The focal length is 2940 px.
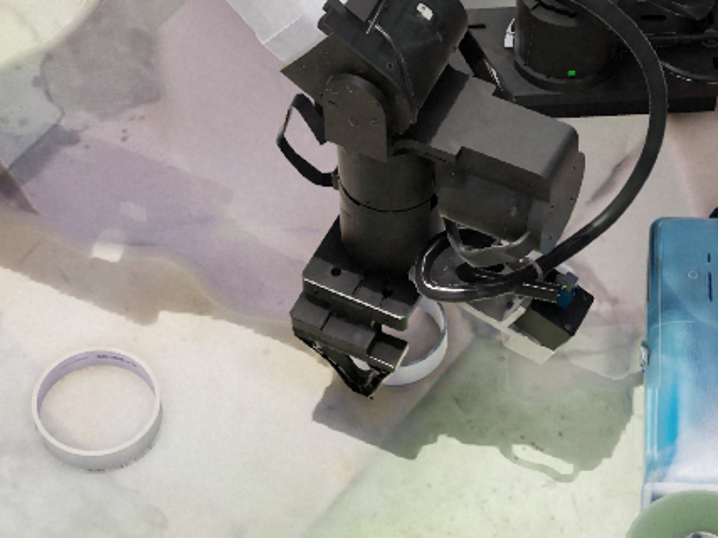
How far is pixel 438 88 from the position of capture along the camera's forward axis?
149.8 cm

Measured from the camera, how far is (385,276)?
158.3 centimetres

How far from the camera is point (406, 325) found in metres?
1.574

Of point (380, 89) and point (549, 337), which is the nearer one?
point (380, 89)

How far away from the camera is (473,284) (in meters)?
1.553

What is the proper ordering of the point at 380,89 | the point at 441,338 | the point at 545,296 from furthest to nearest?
the point at 441,338 → the point at 545,296 → the point at 380,89

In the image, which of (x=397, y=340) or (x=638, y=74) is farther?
(x=638, y=74)

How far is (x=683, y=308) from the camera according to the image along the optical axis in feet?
5.386

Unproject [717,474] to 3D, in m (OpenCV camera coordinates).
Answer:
(0.192, 0.110, 1.577)

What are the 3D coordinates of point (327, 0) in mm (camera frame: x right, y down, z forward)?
(-16, -130, 1430)

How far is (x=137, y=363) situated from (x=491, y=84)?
0.301 m

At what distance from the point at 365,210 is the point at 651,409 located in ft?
0.661

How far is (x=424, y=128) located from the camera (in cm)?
148.4

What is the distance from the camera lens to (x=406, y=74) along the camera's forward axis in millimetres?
1439

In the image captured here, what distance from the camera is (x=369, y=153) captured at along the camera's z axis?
4.860 ft

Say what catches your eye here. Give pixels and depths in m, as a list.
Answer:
- tape roll (100,463): 1.645 m
- blue angle grinder (685,402): 1.605 m
- power cord (717,210): 1.702 m

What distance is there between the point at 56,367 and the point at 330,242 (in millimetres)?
188

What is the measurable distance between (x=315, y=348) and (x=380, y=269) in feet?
0.231
